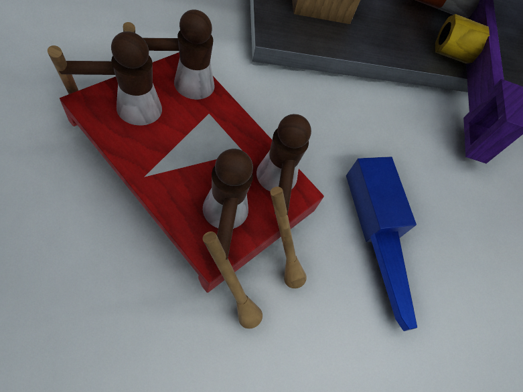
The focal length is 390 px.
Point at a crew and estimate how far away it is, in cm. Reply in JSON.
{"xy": [178, 124], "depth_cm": 10.8}
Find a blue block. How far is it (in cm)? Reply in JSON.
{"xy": [372, 188], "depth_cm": 13.0}
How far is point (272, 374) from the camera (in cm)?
10.7
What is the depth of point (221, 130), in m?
0.11
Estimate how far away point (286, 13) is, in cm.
16.3
